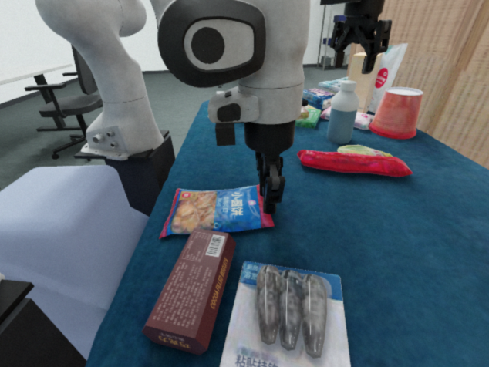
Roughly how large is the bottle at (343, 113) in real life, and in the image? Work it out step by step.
Actual size ≈ 13.9 cm
Opposite edges: (340, 144), (347, 91)
Size in pixels = sqrt((347 - 340)^2 + (144 - 91)^2) = 53 px
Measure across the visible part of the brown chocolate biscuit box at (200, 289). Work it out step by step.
Actual size ≈ 6.8 cm
Opposite edges: (166, 280), (222, 296)
Size in pixels = sqrt((222 - 166)^2 + (296 - 280)^2) = 58 px
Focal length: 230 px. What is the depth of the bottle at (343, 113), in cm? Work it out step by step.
Distance from the camera = focal length * actual size / size in pixels = 230 * 13.9 / 53 = 60.3 cm
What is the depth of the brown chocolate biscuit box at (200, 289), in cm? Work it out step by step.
Distance from the camera = focal length * actual size / size in pixels = 230 * 6.8 / 58 = 27.0 cm
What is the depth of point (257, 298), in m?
0.272
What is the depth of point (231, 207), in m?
0.403
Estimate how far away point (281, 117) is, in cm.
29.1
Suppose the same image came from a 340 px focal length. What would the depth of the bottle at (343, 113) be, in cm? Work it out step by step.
Distance from the camera = focal length * actual size / size in pixels = 340 * 13.9 / 53 = 89.2 cm
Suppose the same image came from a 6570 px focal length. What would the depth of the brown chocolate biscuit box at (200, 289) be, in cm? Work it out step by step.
Distance from the camera = focal length * actual size / size in pixels = 6570 * 6.8 / 58 = 770.3 cm
